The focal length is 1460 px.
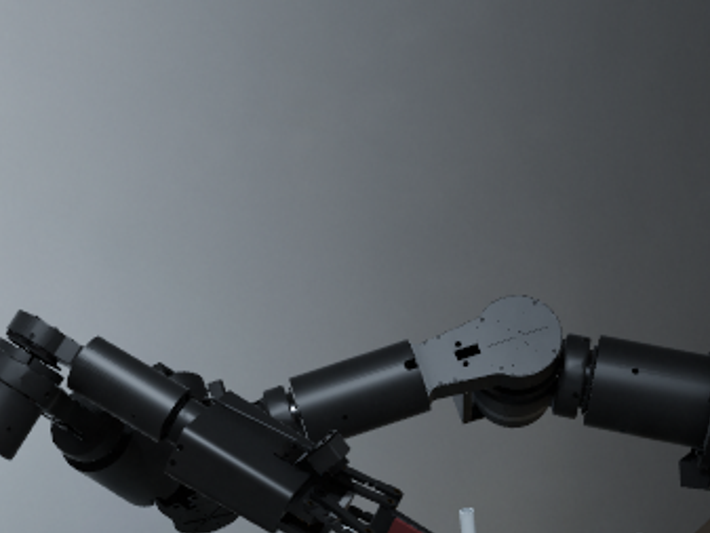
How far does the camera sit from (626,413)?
4.695 feet

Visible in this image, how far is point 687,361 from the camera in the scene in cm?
143.6

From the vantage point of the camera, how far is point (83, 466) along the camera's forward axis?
1.201 metres

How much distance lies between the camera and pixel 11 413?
108.1cm

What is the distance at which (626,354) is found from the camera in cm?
143.9

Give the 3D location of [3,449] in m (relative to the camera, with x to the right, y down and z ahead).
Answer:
(-0.264, 0.137, 1.082)

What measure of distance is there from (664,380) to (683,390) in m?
0.020

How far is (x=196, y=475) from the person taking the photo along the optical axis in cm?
105.3

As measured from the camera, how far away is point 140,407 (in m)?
1.083

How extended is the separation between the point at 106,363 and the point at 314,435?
338 mm

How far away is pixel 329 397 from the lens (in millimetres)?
1379

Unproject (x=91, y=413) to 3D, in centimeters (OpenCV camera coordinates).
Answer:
(-21.3, 11.9, 116.9)

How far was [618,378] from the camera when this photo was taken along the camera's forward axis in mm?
1428

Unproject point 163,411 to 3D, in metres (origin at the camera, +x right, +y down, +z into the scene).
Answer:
(-0.143, 0.108, 1.080)

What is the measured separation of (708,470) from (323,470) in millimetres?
533
